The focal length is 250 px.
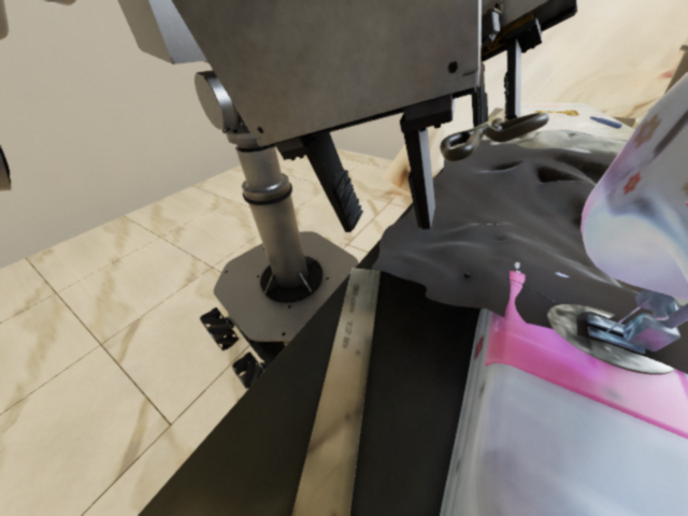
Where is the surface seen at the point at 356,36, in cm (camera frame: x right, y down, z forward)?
(0.6, -10.2, 11.5)

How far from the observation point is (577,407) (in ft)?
0.428

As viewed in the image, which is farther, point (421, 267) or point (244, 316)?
point (244, 316)

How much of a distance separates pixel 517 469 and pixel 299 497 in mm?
135

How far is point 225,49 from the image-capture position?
0.139 m

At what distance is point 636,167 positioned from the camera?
0.333 feet

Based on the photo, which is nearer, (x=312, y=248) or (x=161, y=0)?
(x=161, y=0)

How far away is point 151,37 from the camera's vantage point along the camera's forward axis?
1.357 feet

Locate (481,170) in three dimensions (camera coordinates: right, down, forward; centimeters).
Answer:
(24.8, -15.9, 44.9)

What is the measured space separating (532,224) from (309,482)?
346 millimetres

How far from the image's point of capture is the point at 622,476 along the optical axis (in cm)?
11.1

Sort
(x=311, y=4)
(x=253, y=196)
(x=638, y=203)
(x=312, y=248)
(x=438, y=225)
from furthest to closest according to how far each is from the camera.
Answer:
(x=312, y=248) → (x=253, y=196) → (x=438, y=225) → (x=311, y=4) → (x=638, y=203)

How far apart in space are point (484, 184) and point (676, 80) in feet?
2.114

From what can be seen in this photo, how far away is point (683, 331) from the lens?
0.157m

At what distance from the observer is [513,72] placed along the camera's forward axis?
0.890ft

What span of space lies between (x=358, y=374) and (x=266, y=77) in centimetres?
22.8

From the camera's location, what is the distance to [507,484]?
0.352 ft
